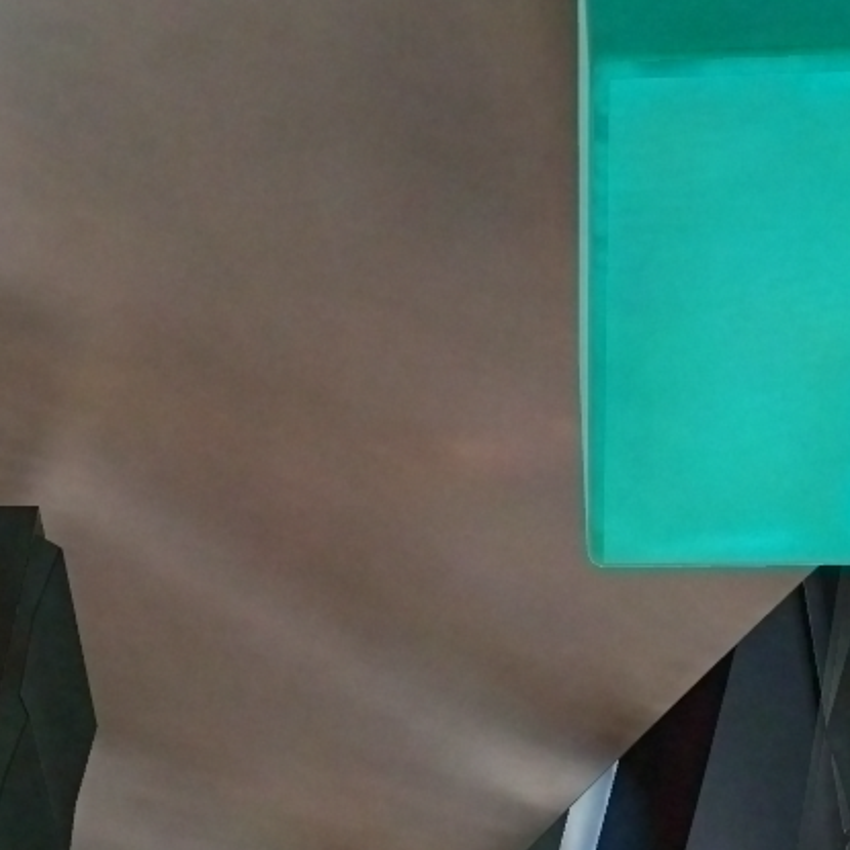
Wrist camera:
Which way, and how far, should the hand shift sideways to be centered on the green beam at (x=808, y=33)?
2.6 cm right or so.

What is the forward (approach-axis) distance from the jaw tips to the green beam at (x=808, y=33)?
3.7 cm ahead.

